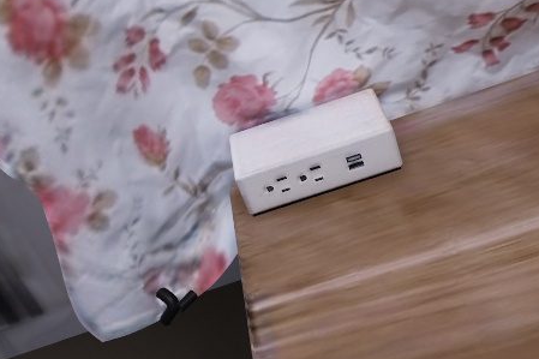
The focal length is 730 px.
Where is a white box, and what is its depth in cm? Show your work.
Location: (333, 130)
Endpoints: (235, 178), (392, 126)
Size in the image = √((392 − 235)² + (178 − 126)²) = 165 px
Actual size ≈ 14.0 cm
Depth = focal length × actual size / size in the image = 730 × 14.0 / 165 = 61.9 cm
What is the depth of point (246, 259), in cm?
60.6
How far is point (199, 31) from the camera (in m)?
0.62
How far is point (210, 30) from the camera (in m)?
0.62
